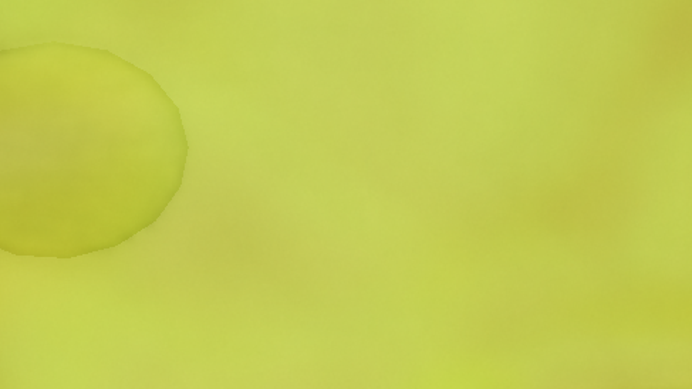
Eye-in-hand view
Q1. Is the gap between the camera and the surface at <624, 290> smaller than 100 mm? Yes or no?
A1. yes

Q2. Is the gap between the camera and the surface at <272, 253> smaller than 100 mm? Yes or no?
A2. yes

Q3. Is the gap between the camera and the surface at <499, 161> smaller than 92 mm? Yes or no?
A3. yes

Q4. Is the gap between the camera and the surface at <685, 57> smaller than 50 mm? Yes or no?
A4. no

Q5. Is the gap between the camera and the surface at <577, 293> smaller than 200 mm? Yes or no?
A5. yes

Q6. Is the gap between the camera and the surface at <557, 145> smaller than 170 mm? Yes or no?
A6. yes

